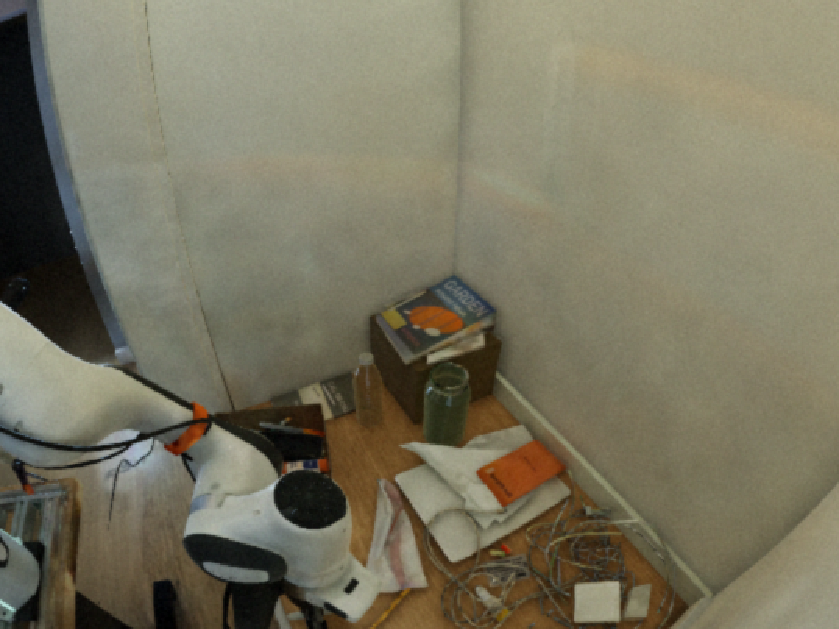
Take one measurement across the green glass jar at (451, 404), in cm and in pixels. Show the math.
Physical size ≈ 8.7 cm
Edges: (424, 403), (469, 405)
Apparent size = √((469 - 424)² + (405 - 403)²) = 45 px
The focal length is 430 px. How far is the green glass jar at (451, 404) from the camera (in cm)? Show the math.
Depth = focal length × physical size / apparent size = 430 × 8.7 / 45 = 83.1 cm
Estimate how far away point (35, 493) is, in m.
0.706
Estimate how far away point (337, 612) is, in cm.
41.8
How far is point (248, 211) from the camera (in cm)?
75.7
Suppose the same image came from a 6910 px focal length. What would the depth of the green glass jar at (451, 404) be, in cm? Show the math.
Depth = focal length × physical size / apparent size = 6910 × 8.7 / 45 = 1335.9 cm
